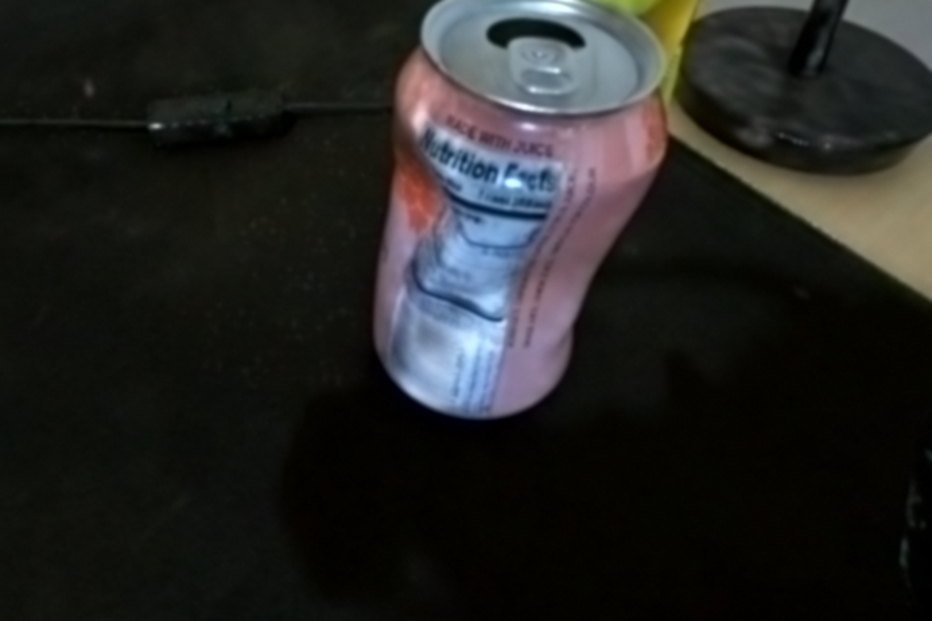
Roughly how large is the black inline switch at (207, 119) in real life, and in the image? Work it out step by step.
True size ≈ 5.7 cm
Edges: (148, 126), (281, 111)
Size in pixels = √((281 - 148)² + (126 - 111)²) = 134 px
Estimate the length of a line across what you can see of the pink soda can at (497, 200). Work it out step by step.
True size ≈ 6.4 cm
Edges: (392, 190), (632, 213)
Size in pixels = √((632 - 392)² + (213 - 190)²) = 241 px
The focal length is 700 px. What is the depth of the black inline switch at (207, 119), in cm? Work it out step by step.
Depth = focal length · true size / size in pixels = 700 · 5.7 / 134 = 29.8 cm
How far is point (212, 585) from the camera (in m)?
0.186
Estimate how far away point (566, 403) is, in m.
0.226
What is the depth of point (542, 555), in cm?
19.2
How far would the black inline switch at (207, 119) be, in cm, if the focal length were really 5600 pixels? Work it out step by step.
Depth = focal length · true size / size in pixels = 5600 · 5.7 / 134 = 238.2 cm
